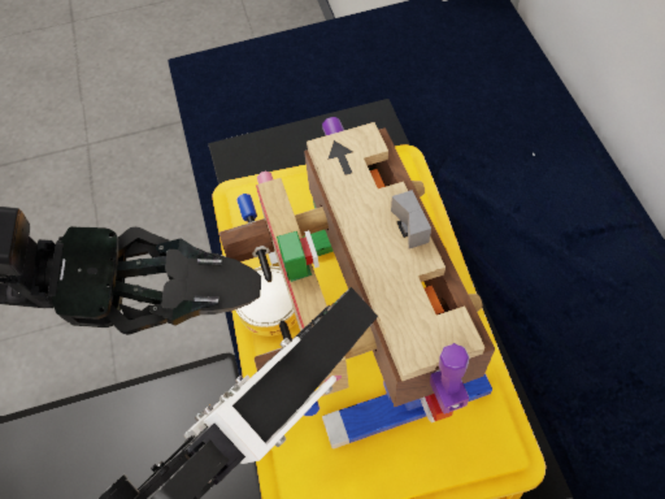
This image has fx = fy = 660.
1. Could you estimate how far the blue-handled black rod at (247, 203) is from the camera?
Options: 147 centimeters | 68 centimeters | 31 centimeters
68 centimeters
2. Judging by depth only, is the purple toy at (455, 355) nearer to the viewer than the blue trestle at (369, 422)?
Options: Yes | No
Yes
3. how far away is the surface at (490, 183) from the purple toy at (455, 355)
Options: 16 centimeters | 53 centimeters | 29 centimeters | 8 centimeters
53 centimeters
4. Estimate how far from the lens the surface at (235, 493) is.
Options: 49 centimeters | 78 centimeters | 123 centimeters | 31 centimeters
123 centimeters
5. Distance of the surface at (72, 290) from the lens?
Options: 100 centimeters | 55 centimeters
55 centimeters
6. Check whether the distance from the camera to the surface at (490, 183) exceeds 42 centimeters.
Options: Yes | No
Yes
